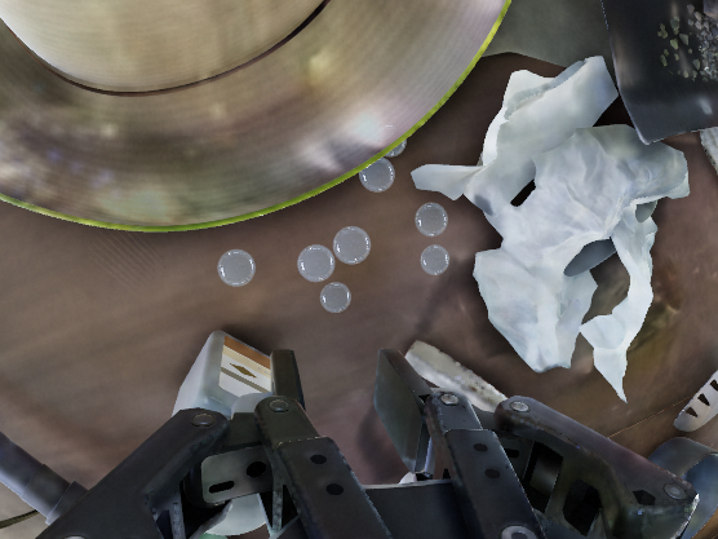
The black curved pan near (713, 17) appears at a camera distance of 259 millimeters.
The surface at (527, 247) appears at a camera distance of 262 millimeters.
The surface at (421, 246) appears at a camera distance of 268 millimeters.
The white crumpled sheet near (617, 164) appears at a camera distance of 252 millimeters.
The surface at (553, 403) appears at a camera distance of 306 millimeters.
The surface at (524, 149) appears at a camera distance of 258 millimeters.
